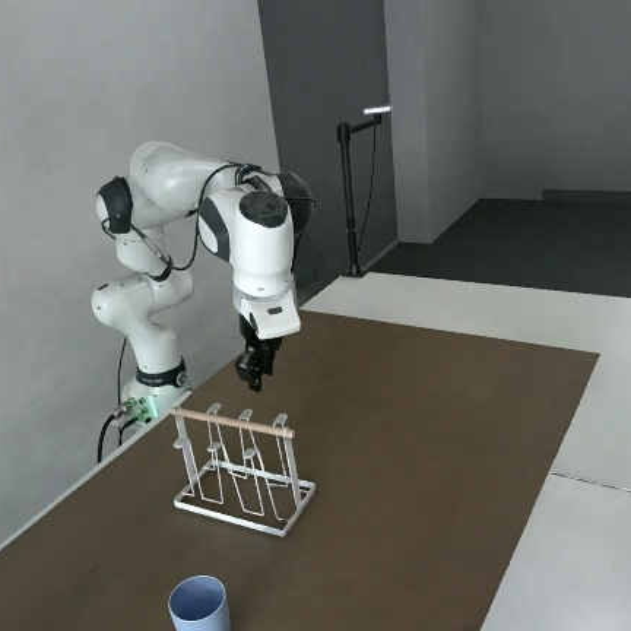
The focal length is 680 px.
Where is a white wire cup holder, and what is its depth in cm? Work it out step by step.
Pixel: (259, 427)
Edges: (231, 522), (248, 409)
Apparent size = sqrt((248 - 231)^2 + (522 - 409)^2) = 114 px
True size ≈ 19.9 cm
Distance = focal length * true size / apparent size = 680 * 19.9 / 114 = 118.7 cm
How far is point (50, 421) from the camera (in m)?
2.029
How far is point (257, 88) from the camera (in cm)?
265.7
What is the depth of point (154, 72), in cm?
219.2
